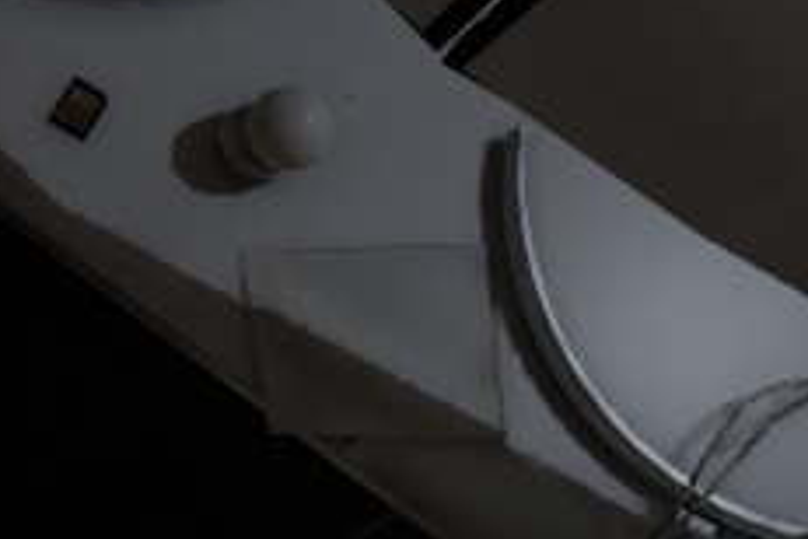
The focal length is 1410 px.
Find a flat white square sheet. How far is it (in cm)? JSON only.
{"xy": [397, 379], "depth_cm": 81.9}
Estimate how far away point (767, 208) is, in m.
0.609
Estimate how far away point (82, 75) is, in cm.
80.7
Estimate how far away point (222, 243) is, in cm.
80.9
